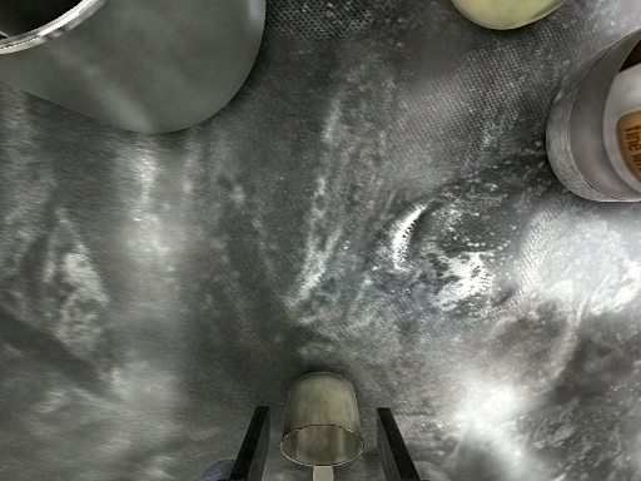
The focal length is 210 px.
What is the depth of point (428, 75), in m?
0.106
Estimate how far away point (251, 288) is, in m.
0.125
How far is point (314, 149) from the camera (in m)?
0.112
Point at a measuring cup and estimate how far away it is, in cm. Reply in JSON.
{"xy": [304, 441], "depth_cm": 12.1}
